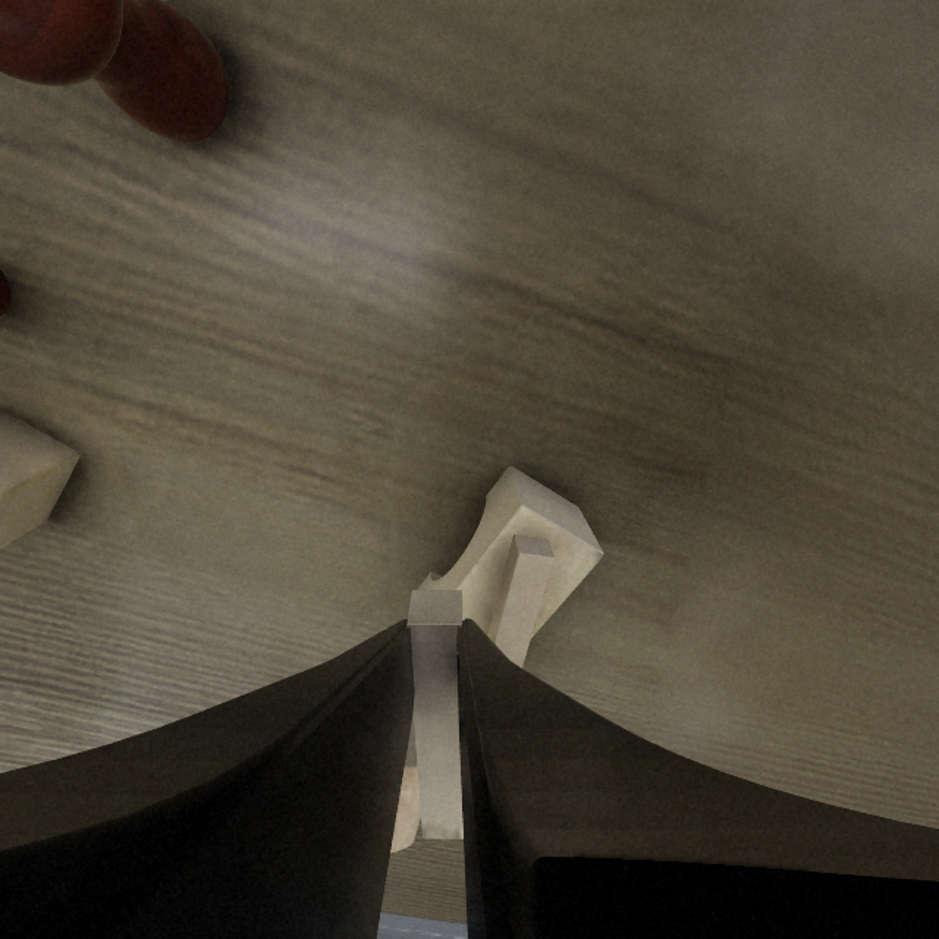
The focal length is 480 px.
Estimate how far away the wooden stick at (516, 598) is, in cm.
13.1
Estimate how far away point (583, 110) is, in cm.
12.0
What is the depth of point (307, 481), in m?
0.154
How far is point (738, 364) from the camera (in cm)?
14.5
